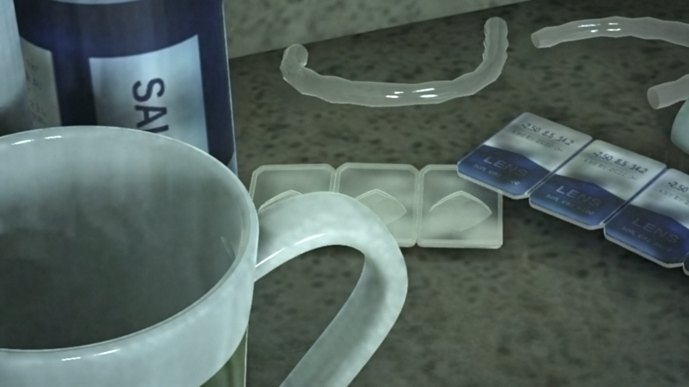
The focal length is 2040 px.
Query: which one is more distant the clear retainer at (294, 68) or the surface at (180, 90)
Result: clear retainer at (294, 68)
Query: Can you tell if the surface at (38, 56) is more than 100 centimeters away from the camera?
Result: No.
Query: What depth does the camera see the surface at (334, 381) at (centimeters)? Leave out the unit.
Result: 53.4
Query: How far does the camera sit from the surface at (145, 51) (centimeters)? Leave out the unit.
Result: 57.7
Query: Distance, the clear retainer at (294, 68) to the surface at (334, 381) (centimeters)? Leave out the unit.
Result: 23.5
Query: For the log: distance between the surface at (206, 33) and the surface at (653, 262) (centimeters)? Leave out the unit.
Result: 17.1
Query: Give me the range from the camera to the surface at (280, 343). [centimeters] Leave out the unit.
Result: 63.0
